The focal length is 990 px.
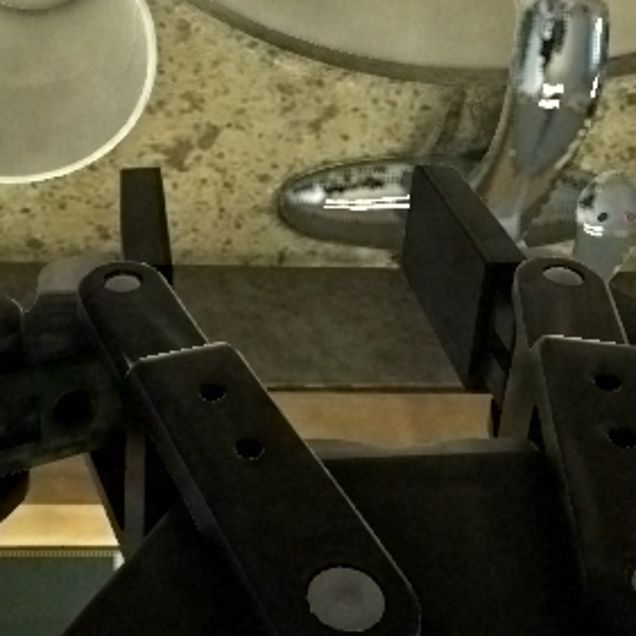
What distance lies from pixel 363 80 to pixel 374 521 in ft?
1.132

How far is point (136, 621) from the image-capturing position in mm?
85

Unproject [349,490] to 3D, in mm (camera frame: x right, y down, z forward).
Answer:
(3, 16, 101)

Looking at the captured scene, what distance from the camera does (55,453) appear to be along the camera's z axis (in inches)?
4.95

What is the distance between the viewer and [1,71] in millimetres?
333

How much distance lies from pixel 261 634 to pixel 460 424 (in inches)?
14.13

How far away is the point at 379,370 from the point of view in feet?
1.470

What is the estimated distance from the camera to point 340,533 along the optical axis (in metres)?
0.086

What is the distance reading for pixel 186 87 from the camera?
1.342 feet

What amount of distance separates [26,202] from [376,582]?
1.274ft

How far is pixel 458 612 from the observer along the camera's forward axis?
0.297 feet

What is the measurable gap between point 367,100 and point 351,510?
358 mm

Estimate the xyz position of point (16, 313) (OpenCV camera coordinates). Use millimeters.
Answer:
(-36, 0, 117)

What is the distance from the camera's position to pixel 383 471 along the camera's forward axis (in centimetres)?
10.4

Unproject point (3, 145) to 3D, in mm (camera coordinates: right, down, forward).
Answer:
(-102, -55, 306)

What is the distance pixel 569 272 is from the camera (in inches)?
5.40
